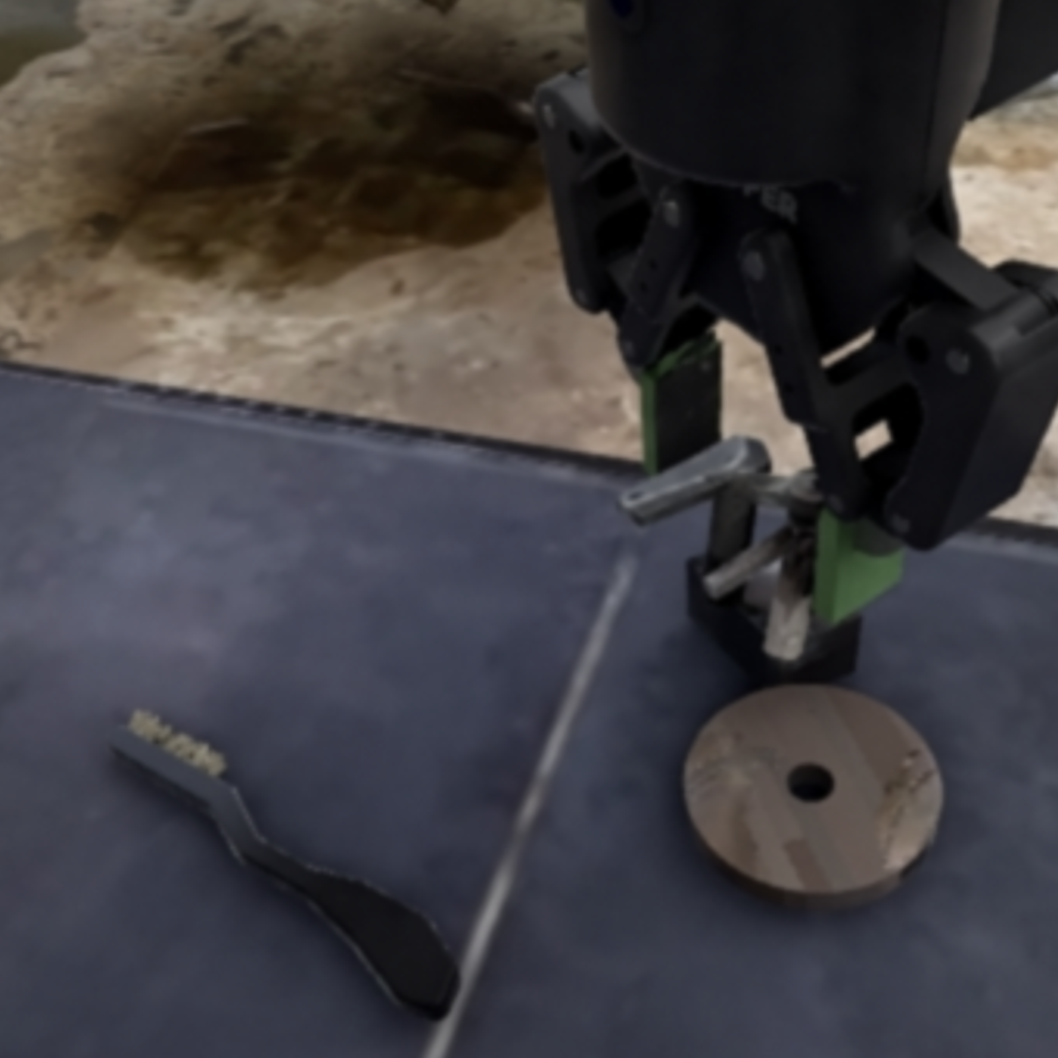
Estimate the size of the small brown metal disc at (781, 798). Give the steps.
Actual size ≈ 6.4 cm
Endpoints: (684, 798), (942, 798)
Size in pixels = 942 - 684 = 258 px
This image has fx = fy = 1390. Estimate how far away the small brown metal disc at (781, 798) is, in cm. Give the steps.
Distance from the camera = focal length * actual size / size in pixels = 1390 * 6.4 / 258 = 34.5 cm
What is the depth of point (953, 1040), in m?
0.319
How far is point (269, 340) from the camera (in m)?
0.819
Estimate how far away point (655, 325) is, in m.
0.333
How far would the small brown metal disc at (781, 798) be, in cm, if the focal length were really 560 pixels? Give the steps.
Distance from the camera = focal length * actual size / size in pixels = 560 * 6.4 / 258 = 13.9 cm
